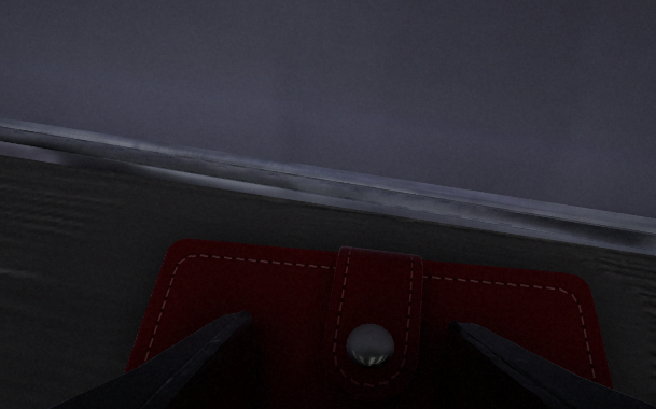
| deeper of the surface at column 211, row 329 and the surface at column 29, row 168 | The surface at column 29, row 168 |
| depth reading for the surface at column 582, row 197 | 19.6 cm |
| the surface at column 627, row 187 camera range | 18.8 cm |
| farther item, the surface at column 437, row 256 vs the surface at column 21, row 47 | The surface at column 21, row 47 |
